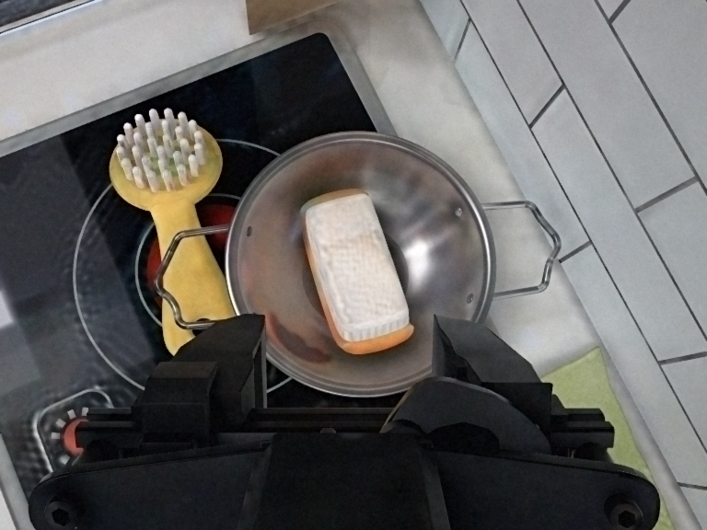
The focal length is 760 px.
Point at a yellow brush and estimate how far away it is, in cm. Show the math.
Pixel: (185, 151)
Edge pixels: (135, 118), (196, 213)
Size in the image = √((196 − 135)² + (213 − 118)²) = 113 px
Physical size ≈ 4.3 cm
Distance from the camera = focal length × physical size ÷ size in the image = 760 × 4.3 ÷ 113 = 28.9 cm
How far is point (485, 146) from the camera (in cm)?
32.6
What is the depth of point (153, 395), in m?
0.136
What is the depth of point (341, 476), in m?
0.109
